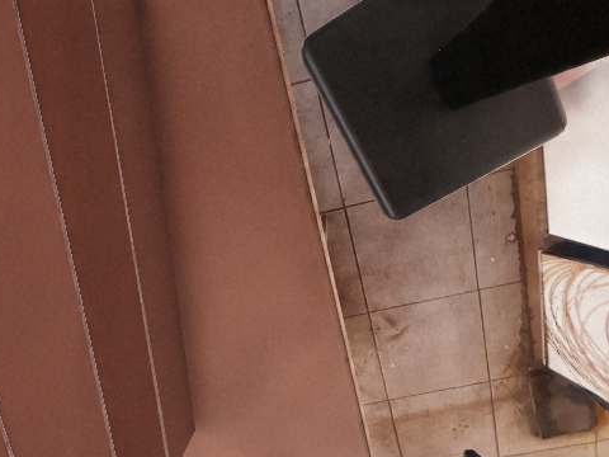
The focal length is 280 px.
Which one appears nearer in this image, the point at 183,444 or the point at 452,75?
the point at 183,444

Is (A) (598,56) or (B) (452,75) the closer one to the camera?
(A) (598,56)

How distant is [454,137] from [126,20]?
2.784 ft

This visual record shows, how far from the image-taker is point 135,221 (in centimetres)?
6.9

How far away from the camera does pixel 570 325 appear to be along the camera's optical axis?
95.5 cm

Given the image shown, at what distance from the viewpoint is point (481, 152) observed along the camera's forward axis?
0.75 meters

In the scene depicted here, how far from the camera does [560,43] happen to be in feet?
1.15

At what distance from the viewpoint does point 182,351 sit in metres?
0.09

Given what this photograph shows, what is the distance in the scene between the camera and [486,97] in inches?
21.98

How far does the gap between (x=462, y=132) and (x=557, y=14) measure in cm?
42.1

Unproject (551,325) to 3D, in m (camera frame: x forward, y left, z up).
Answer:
(1.032, -0.984, -0.383)

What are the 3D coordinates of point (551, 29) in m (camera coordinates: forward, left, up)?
(0.353, -0.337, 0.270)

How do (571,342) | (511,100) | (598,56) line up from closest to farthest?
(598,56) → (511,100) → (571,342)

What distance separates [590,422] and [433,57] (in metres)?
1.69

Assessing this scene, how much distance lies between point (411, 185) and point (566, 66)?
445 mm

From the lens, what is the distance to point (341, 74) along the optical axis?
2.413 ft

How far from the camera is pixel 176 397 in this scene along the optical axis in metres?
0.09

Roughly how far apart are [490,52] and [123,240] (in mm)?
648

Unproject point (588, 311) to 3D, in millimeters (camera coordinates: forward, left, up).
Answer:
(876, -971, -282)

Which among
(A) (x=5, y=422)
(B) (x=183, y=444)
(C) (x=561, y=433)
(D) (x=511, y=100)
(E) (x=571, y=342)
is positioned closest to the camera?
(A) (x=5, y=422)

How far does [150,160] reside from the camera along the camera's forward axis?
74 millimetres

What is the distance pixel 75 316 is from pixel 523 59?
0.61 metres

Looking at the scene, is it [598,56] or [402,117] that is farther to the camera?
[402,117]
